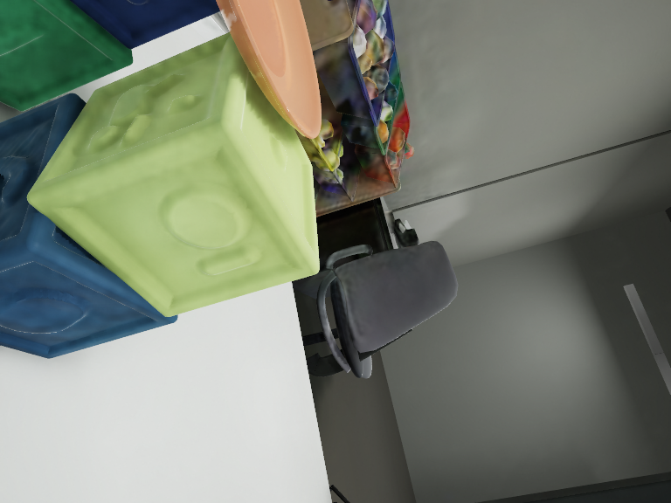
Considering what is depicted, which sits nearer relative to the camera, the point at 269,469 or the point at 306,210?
the point at 306,210

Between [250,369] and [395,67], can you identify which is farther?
[395,67]

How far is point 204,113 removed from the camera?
0.096 meters

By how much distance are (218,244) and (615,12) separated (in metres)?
1.928

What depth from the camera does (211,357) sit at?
24.8cm

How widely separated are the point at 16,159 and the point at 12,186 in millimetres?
10

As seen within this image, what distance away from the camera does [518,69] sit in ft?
5.532

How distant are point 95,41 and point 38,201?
0.075 metres

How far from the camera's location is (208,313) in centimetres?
25.8

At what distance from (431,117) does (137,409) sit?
1.897 meters

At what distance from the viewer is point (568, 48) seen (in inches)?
64.12

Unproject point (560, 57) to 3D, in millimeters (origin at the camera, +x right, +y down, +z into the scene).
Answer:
(897, -775, 1669)

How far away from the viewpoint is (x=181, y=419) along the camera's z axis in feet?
0.676

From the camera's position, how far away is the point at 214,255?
11.6cm

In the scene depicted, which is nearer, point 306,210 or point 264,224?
point 264,224

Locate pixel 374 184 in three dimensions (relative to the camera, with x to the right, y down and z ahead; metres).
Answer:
(0.163, -0.280, 1.756)

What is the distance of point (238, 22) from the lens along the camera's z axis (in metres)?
0.091
